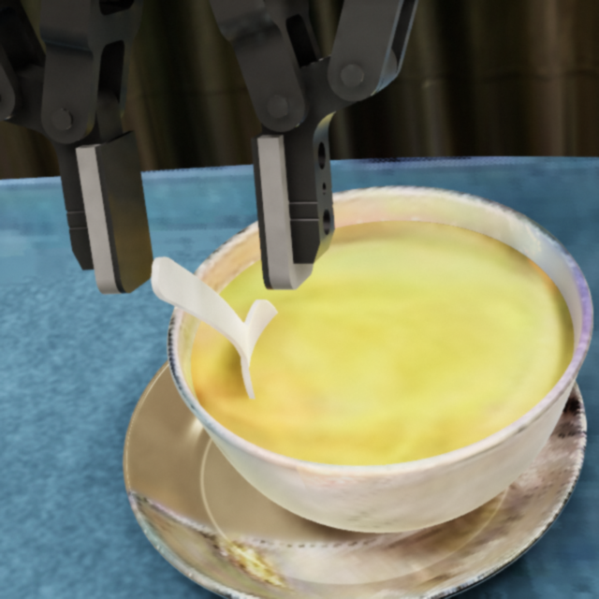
distance from camera to the white spoon near (171, 276):
368 millimetres
true distance the white spoon near (171, 276) to the spot at pixel (451, 395):
102 millimetres
distance from camera to the spot at pixel (436, 221):
490 millimetres
point-to-point distance the spot at pixel (128, 491)–the spot at pixel (192, 367):
46 millimetres
sensor-to-spot at pixel (128, 491) distance:
469 millimetres
range to the spot at pixel (53, 106):
370 millimetres
deeper object, the spot at pixel (192, 367) vs the spot at pixel (152, 345):
the spot at pixel (152, 345)
